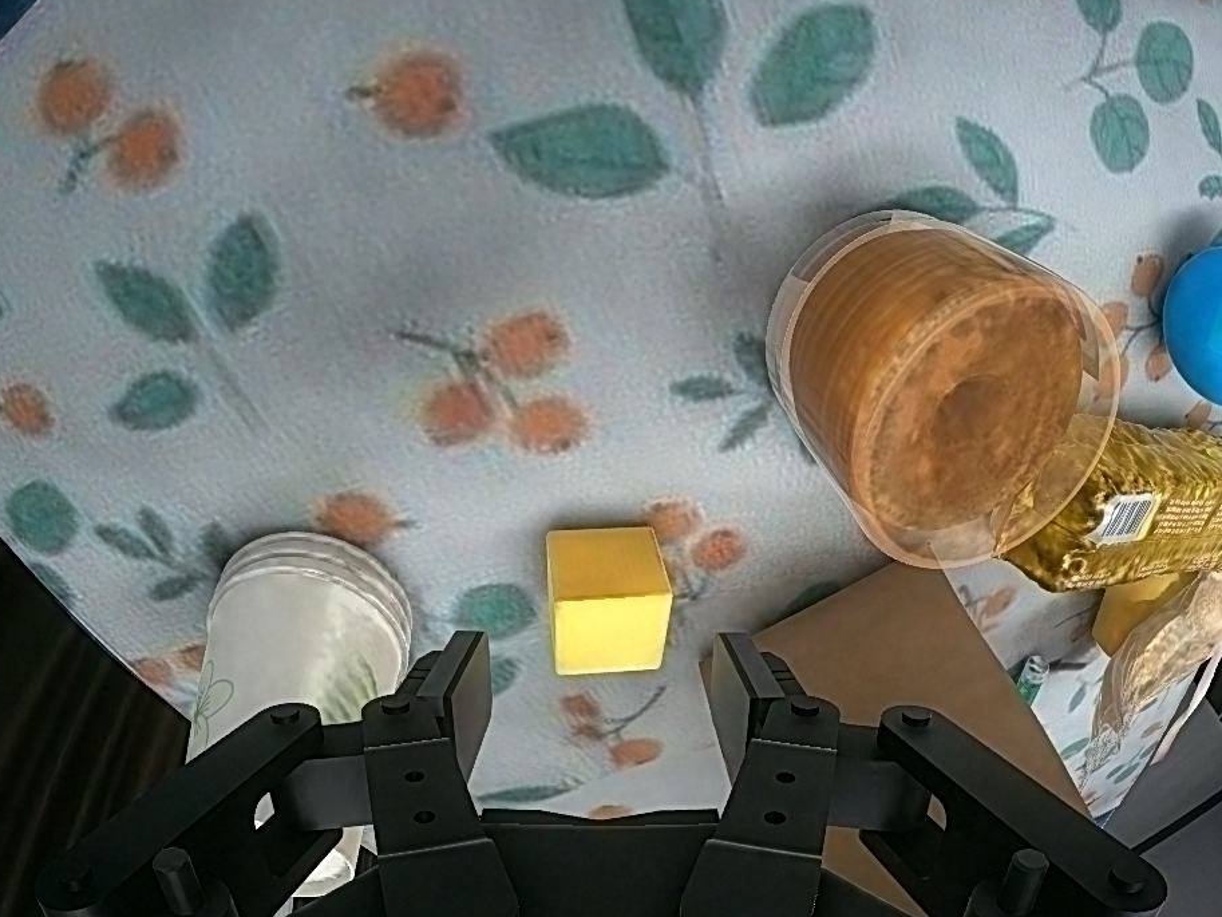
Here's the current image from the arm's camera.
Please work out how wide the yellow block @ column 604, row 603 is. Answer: Probably around 3.9 centimeters.
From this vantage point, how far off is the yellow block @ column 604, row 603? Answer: Around 20.0 centimeters.
